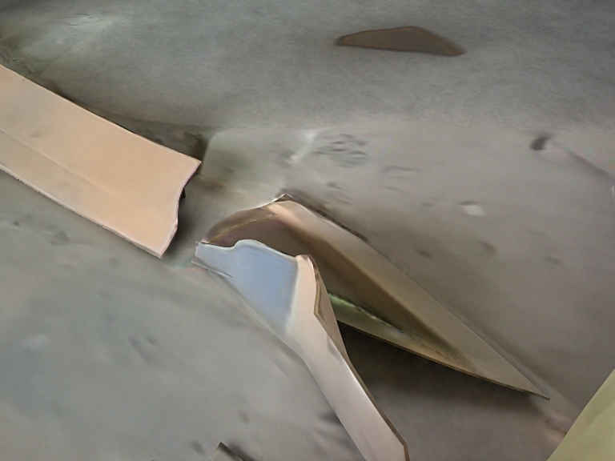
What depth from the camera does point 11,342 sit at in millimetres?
451

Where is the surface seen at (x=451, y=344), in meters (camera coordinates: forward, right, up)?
(0.455, 0.134, -0.106)

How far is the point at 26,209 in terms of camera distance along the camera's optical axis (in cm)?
56.8

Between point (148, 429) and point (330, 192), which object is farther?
point (330, 192)

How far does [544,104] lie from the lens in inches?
31.83

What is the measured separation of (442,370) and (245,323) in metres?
0.19

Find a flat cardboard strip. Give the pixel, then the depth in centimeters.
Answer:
(145, 215), 53.9 centimeters

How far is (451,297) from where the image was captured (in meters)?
0.52

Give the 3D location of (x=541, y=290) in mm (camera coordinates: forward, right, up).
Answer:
(534, 256, -65)

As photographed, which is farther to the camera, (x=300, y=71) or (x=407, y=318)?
(x=300, y=71)

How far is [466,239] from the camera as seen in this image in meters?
0.58

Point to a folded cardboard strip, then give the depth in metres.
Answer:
(339,277), 0.500 metres

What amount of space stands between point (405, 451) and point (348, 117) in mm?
529

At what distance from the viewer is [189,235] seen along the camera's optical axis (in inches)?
21.71

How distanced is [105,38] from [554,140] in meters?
0.75

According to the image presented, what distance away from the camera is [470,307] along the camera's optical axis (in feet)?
1.67

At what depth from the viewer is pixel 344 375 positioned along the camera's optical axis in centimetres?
38.7

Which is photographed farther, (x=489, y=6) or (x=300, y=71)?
(x=489, y=6)

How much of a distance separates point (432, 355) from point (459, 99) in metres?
0.51
